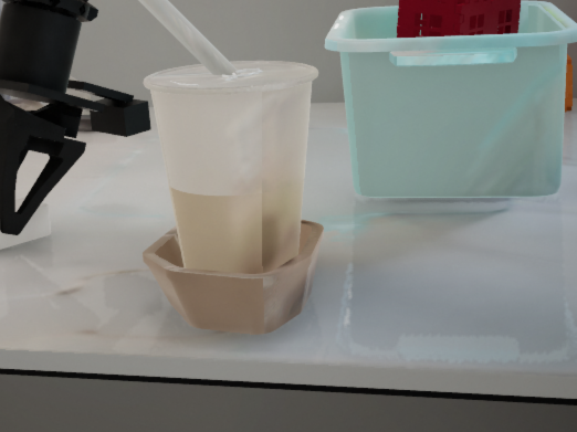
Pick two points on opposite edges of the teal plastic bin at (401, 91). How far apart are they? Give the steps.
Real size: about 15.2 cm
Edge pixels: (344, 99), (564, 99)
Size in pixels = 564 - 344 = 220 px
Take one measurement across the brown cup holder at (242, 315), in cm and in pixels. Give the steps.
Real size: about 8.6 cm
Edge pixels: (158, 283), (313, 275)
Size in pixels = sqrt((313 - 158)^2 + (283 - 275)^2) = 155 px
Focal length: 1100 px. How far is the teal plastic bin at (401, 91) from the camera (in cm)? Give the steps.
Depth = focal length * real size / size in pixels = 1100 * 15.2 / 220 = 76.0 cm
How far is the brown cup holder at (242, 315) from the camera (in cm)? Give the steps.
Depth = focal length * real size / size in pixels = 1100 * 8.6 / 155 = 61.0 cm
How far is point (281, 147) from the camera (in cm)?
57.8
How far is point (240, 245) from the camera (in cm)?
58.7
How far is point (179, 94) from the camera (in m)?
0.573
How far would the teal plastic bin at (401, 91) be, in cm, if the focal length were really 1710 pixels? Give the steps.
Depth = focal length * real size / size in pixels = 1710 * 15.2 / 220 = 118.1 cm
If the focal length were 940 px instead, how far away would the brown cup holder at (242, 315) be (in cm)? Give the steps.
Depth = focal length * real size / size in pixels = 940 * 8.6 / 155 = 52.2 cm
